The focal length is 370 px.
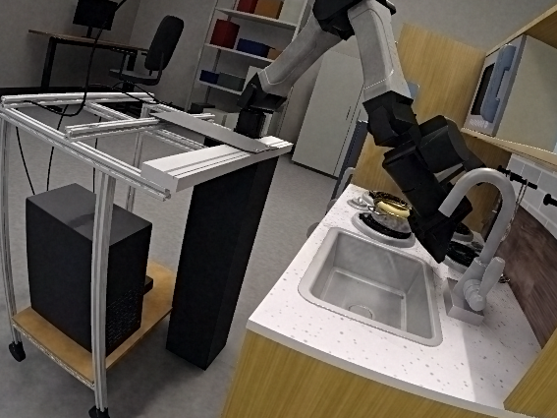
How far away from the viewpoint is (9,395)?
0.669 m

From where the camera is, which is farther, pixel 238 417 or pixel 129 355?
pixel 129 355

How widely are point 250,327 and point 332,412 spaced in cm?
12.8

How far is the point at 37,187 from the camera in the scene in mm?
1668

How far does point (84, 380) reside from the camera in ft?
2.191

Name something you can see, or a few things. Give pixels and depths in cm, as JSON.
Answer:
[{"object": "tap lever", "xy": [494, 267], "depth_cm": 39.5}, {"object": "tap spout", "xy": [454, 202], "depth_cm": 44.1}, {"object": "microwave door handle", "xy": [494, 72], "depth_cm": 54.1}]

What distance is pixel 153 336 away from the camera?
1.070 metres

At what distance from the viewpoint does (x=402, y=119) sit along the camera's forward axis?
0.510 meters

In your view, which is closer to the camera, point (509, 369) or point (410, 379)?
point (410, 379)

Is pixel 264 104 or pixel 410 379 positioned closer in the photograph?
pixel 410 379

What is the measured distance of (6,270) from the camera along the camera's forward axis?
66.7 cm

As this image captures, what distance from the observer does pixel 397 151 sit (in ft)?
1.669

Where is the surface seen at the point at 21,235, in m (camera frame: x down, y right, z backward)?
(0.121, -1.060, -1.267)

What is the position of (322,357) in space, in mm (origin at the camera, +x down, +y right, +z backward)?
(141, 40, -329)

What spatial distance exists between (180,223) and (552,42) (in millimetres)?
1713

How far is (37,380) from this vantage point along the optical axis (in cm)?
75.4

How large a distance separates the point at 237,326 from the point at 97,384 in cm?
63.1

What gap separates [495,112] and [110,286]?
79.2 cm
